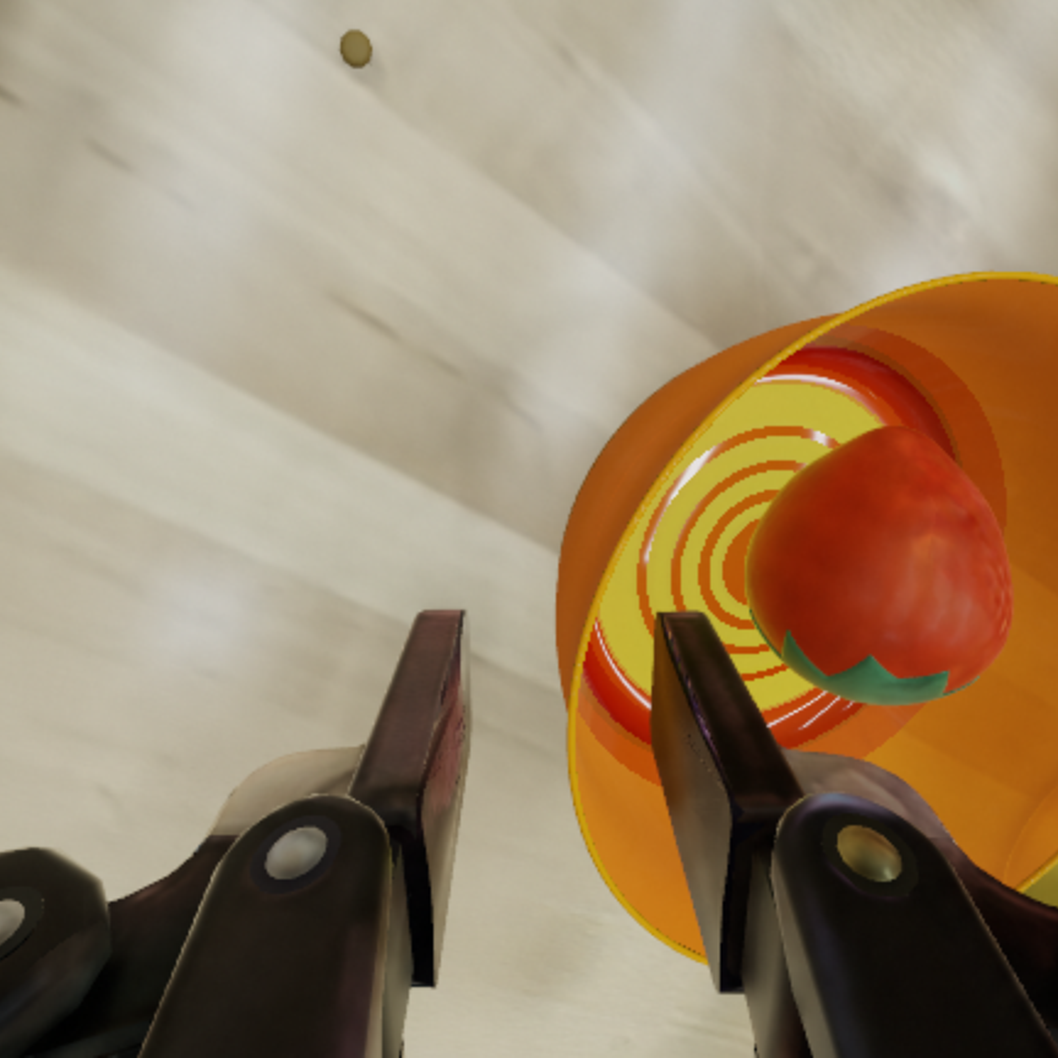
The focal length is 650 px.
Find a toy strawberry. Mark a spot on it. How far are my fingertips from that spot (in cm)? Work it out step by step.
Where the fingertips would meet: at (559, 669), depth ≈ 9.3 cm
Toy strawberry: at (875, 608), depth ≈ 10.1 cm
Ahead = object depth − fingertip depth = 10.1 − 9.3 = 0.8 cm
Right of the fingertips ≈ 5.0 cm
Down from the fingertips ≈ -0.7 cm
Total distance = √(ahead² + right² + down²) = √(0.8² + 5.0² + (-0.7)²) = 5.1 cm
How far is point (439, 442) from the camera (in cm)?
12.1
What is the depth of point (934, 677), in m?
0.104
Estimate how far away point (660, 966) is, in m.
0.172
